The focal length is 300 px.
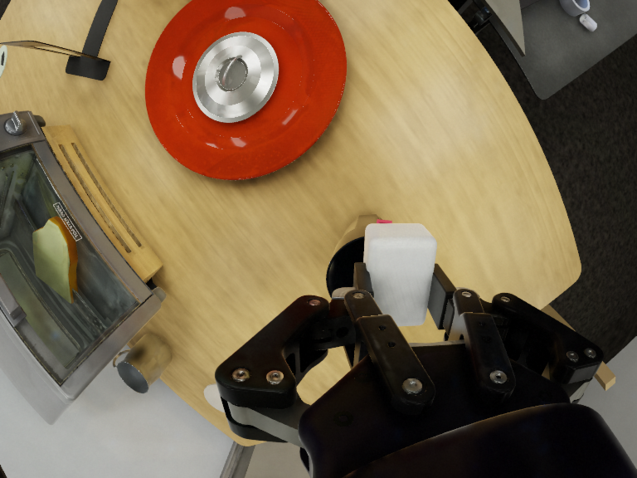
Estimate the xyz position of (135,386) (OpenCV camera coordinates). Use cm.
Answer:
(-31.7, 25.5, 40.3)

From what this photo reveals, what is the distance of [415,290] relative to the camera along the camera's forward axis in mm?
151

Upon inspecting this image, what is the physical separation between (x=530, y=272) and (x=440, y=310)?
0.332 m

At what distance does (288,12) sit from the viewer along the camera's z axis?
0.271 metres

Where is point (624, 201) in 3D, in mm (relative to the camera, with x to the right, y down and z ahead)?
(1630, -201, 968)

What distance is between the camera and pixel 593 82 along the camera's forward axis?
32.51 inches

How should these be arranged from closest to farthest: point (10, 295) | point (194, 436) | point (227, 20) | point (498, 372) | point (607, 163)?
1. point (498, 372)
2. point (10, 295)
3. point (227, 20)
4. point (194, 436)
5. point (607, 163)

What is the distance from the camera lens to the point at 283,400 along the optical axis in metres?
0.073

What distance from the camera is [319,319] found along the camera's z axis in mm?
112

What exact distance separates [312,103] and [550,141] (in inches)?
48.52

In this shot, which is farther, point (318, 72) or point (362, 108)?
point (362, 108)

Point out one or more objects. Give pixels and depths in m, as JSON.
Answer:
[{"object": "small metal container", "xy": [140, 361], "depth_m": 0.395}, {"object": "black metal bookend", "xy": [99, 69], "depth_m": 0.315}, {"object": "red plate", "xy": [196, 141], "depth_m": 0.330}, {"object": "silver pot lid", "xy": [236, 84], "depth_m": 0.304}]

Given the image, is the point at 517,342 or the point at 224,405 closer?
the point at 224,405

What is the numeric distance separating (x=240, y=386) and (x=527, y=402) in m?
0.082

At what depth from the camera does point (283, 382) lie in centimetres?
7.5

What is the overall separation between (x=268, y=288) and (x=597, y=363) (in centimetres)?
37.5

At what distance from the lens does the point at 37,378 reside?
192 mm

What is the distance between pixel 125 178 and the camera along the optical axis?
14.55 inches
